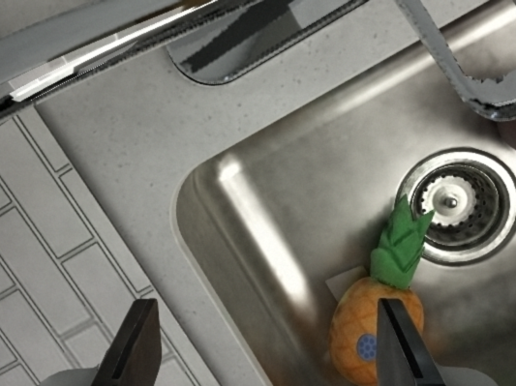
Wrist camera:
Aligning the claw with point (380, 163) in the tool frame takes 11 centimeters right and 3 centimeters down.
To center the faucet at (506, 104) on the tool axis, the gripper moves 7 centimeters right and 6 centimeters up.
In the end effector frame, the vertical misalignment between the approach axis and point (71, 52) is 8 centimeters up.
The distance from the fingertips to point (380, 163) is 33 centimeters.
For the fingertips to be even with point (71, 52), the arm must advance 6 centimeters.
